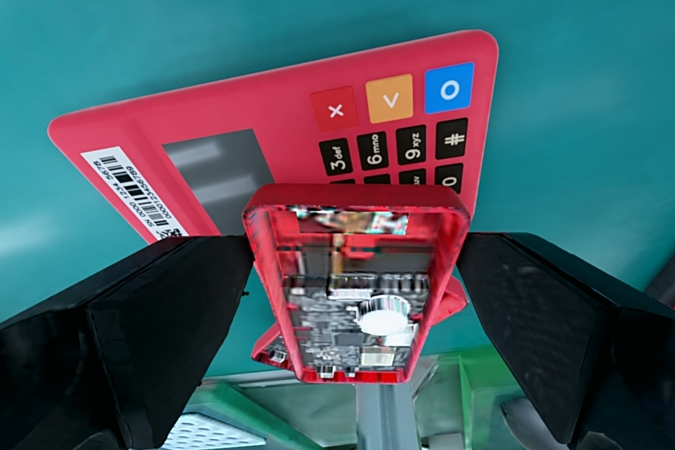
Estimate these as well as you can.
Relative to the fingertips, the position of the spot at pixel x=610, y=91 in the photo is higher.
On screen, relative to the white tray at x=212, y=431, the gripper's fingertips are higher.
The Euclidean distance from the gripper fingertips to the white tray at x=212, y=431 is 14.2 inches.
